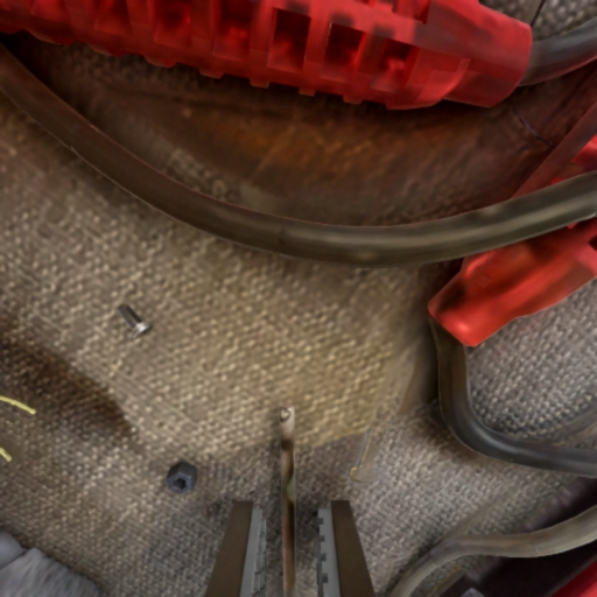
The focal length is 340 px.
the depth at the small nut at column 185, row 476?

Somewhere near 8.4 cm.

Measured only along the gripper's pointing direction, how far away from the fingertips is the long bolt at column 286, row 407?

0.7 cm in the pointing direction.

How far is the small nut at column 185, row 476 laterally from where the fingertips are?

2.6 cm to the left to line up with the small nut at column 185, row 476.

